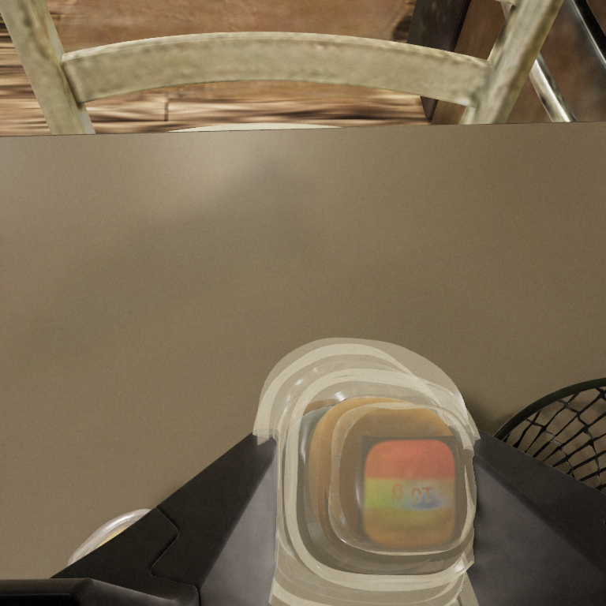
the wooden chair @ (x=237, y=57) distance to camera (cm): 57
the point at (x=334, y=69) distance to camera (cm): 58
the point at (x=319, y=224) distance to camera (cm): 36
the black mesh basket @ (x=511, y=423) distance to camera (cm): 19
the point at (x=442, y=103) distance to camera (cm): 154
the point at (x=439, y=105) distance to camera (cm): 157
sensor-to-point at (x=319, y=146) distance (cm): 39
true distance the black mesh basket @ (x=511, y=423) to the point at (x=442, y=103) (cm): 148
